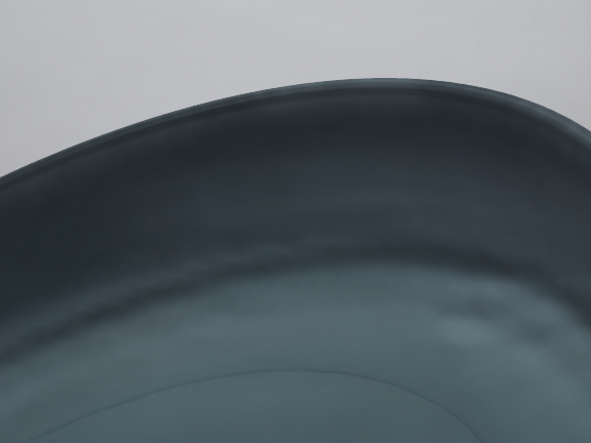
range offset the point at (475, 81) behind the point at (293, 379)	6.8 cm
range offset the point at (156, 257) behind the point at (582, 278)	7.0 cm
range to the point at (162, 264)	49.0 cm
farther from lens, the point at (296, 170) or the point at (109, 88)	the point at (109, 88)
